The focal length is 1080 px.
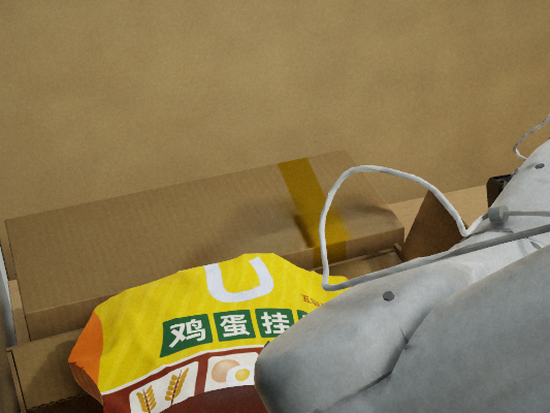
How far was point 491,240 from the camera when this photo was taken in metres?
0.394

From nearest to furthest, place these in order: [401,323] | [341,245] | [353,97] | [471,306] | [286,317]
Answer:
[471,306]
[401,323]
[286,317]
[341,245]
[353,97]

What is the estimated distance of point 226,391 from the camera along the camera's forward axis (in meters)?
0.682

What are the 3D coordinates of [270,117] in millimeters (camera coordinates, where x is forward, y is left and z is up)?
(1067, 4, 88)

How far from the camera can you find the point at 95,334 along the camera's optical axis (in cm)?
75.4

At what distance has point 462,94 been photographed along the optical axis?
111.7 cm

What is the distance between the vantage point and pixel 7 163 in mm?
1014

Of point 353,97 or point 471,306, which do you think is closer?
point 471,306

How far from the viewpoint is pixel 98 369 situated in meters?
0.717

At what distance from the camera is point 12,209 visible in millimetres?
1041

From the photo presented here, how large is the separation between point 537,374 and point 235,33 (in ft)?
2.291

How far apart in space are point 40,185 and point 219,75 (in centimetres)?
20.1

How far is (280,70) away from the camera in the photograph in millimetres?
1042

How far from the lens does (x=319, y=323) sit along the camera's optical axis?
1.444 feet

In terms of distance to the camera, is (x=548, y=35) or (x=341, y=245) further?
(x=548, y=35)

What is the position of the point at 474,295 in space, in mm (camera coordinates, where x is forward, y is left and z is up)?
(394, -72, -32)

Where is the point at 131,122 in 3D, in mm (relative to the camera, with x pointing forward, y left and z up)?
(1027, 136, 80)

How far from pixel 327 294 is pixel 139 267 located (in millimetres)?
153

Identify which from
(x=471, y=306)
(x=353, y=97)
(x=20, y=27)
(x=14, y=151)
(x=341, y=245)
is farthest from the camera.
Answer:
(x=353, y=97)

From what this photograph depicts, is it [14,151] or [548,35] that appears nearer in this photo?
[14,151]

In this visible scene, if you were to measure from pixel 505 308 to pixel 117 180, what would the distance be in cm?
72.5

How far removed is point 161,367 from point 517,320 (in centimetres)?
37.6

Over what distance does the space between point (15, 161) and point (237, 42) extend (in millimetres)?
236
